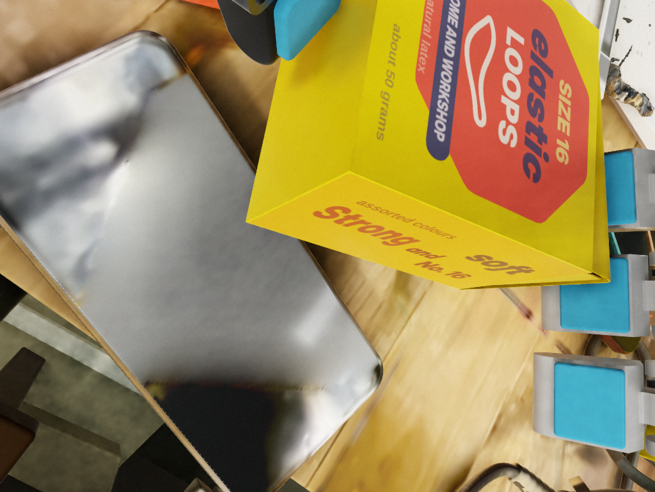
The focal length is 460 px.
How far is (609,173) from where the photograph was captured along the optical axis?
14.3 cm

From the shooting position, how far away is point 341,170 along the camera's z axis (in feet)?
0.300

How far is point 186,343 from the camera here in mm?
159

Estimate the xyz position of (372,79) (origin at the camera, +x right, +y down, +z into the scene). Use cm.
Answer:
(0.9, -3.4, 9.5)

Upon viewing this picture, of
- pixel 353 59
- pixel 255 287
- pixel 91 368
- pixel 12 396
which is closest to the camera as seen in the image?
pixel 353 59

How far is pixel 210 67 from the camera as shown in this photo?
177 millimetres

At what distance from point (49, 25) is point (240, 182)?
0.080 meters

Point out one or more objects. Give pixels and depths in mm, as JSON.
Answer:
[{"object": "shiny grey phone", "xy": [263, 364], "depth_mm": 171}, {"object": "black cable", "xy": [516, 471], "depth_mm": 221}]

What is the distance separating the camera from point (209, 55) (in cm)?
17.7

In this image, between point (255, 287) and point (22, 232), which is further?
point (255, 287)

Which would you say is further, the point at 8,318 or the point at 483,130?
the point at 8,318

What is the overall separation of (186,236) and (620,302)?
0.138 meters

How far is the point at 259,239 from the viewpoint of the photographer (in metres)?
0.172

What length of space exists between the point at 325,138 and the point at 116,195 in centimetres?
8.5

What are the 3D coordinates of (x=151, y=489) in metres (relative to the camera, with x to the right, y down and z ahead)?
(-0.275, 0.379, 0.722)

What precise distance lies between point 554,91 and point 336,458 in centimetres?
16.0

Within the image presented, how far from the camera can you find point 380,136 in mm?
94

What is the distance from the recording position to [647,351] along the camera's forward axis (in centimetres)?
28.1
